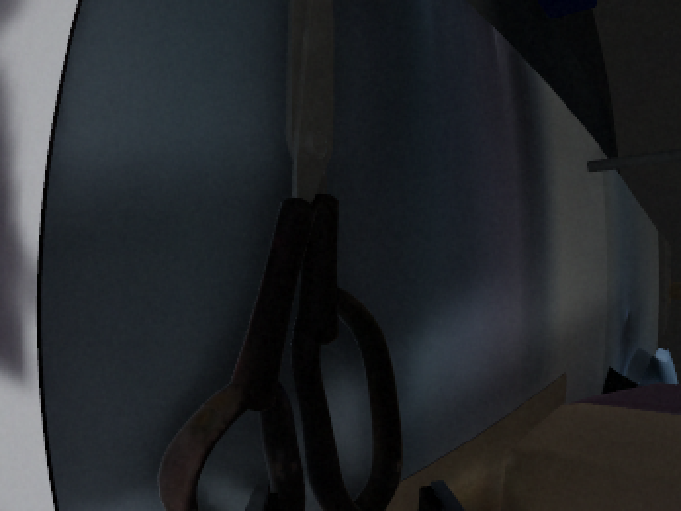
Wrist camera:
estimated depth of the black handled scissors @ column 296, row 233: 12.7 cm
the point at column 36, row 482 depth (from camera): 7.9 cm
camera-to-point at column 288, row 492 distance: 12.4 cm
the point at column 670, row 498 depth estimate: 18.1 cm
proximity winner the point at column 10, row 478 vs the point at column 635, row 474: the point at column 10, row 478
